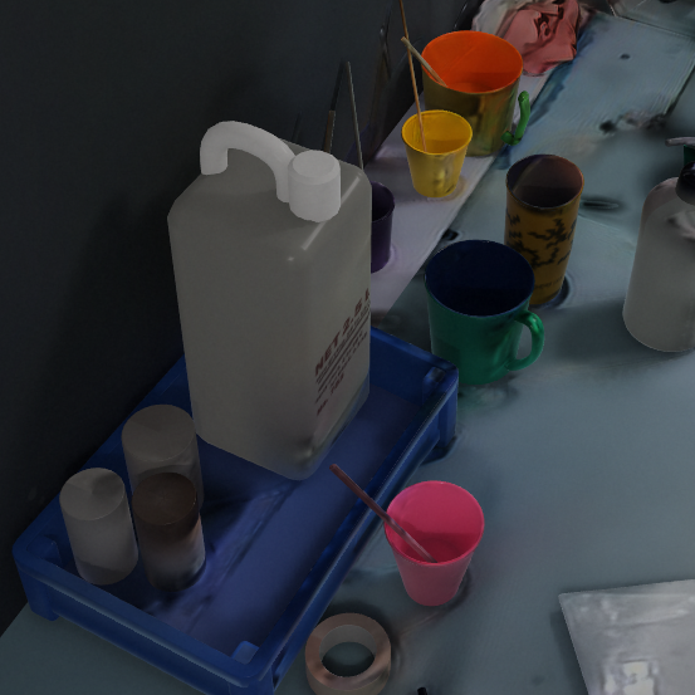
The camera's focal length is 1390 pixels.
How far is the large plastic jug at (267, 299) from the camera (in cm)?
101.5
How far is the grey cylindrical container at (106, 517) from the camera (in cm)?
92.0
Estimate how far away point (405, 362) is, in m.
1.086
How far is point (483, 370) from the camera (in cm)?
114.0
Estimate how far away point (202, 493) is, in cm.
102.8
